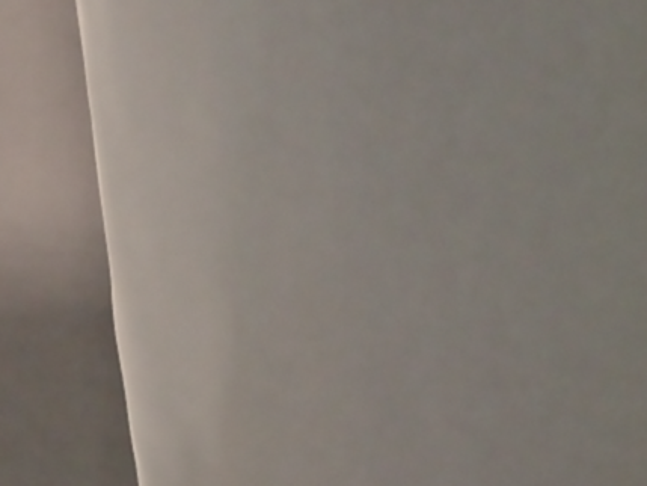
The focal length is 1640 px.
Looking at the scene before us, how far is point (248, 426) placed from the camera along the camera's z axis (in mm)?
71

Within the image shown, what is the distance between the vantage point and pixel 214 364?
0.232 feet

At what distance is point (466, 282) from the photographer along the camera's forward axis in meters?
0.062

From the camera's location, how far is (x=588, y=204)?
6.1 cm

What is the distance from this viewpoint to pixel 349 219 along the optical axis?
0.204 ft

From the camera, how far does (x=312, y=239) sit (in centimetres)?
6.3

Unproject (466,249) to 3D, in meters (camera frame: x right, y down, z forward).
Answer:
(0.005, 0.000, 0.062)

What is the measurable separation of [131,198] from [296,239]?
11mm

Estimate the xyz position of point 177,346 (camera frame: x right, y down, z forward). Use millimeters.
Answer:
(-6, 5, 73)

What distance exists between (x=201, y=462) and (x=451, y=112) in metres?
0.025

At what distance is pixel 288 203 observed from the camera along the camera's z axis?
0.207ft

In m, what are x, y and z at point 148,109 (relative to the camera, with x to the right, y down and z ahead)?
(-0.007, -0.005, 0.067)

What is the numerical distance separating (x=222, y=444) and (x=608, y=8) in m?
0.028

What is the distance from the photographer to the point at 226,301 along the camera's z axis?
0.223 feet

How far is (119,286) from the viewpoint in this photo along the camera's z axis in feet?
0.253
